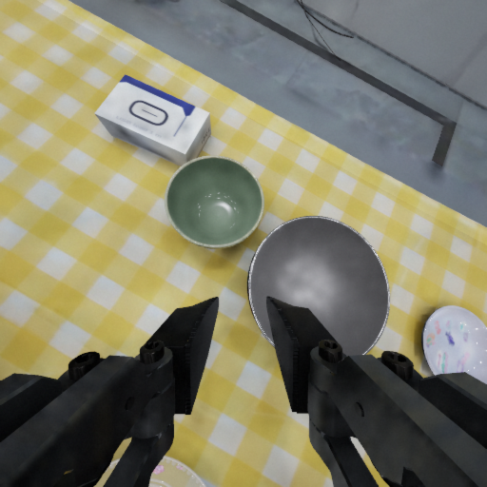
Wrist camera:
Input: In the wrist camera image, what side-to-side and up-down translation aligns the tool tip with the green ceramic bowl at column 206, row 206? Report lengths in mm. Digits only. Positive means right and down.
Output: (-44, -74)
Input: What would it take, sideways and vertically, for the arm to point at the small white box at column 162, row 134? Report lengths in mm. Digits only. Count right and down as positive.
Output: (-90, -152)
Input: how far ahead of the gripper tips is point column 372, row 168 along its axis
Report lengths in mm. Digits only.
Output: 160
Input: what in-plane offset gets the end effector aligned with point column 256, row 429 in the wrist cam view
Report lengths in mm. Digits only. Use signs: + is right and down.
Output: (13, 155)
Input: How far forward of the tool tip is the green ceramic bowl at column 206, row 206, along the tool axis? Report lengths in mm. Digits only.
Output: 111
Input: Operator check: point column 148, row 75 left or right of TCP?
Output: left
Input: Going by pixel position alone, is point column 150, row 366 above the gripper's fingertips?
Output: no
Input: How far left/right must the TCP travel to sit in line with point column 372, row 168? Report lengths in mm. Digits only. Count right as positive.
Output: 188
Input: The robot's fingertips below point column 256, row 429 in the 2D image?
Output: no
